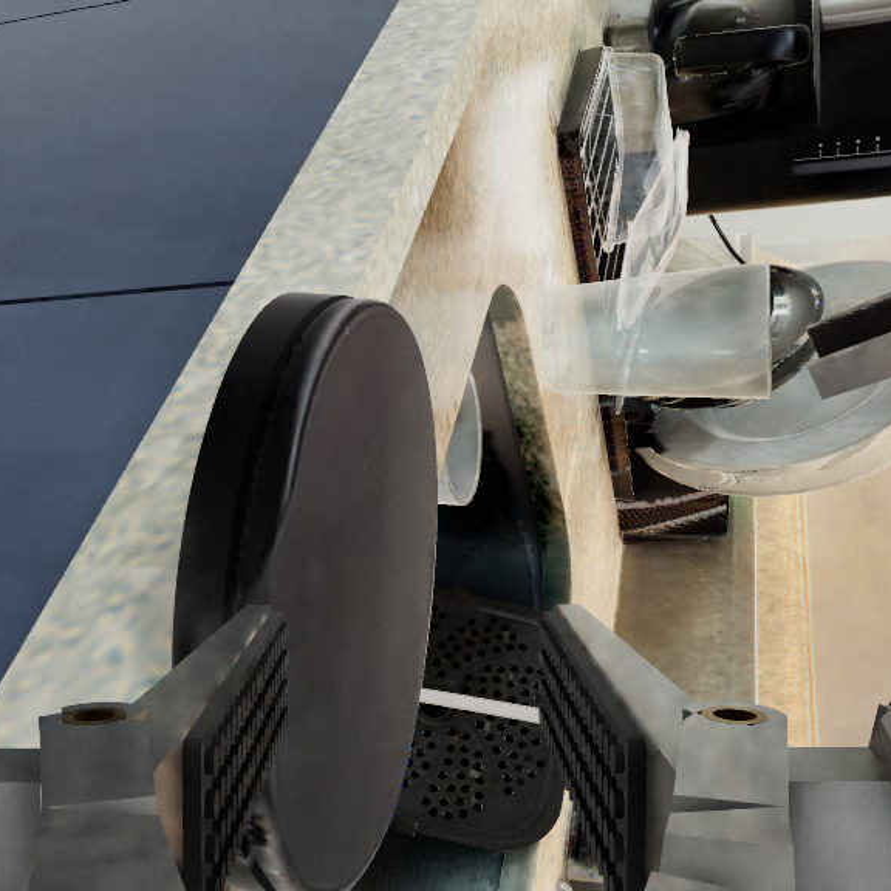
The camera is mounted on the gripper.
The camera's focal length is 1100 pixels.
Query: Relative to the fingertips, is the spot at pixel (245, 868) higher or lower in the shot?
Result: Lower
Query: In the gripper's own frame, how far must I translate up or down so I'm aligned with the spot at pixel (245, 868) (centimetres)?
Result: 6.7 cm down
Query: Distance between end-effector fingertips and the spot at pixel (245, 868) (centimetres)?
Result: Approx. 10.8 cm
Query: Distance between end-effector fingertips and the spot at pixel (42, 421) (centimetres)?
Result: Approx. 27.8 cm
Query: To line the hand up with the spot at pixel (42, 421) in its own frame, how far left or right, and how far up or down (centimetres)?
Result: 14.2 cm left, then 3.9 cm up
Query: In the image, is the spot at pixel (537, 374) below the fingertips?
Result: No
